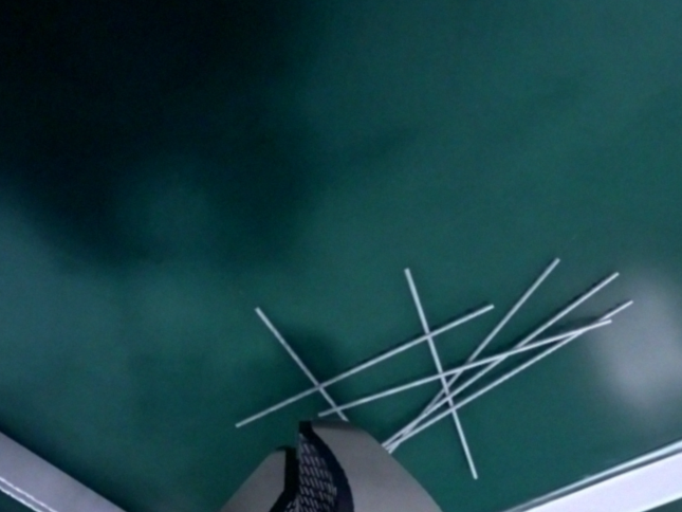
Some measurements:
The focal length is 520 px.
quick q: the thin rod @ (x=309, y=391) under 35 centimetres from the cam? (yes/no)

yes

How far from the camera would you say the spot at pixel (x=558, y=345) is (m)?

Somewhere near 0.183 metres.

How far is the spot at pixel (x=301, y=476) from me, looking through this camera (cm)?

9.7 centimetres or so.

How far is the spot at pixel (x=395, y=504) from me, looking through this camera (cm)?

It's 8.0 centimetres away.

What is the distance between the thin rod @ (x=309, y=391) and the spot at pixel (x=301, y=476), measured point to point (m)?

That's roughly 0.091 metres.

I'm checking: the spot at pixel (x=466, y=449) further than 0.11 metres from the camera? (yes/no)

yes

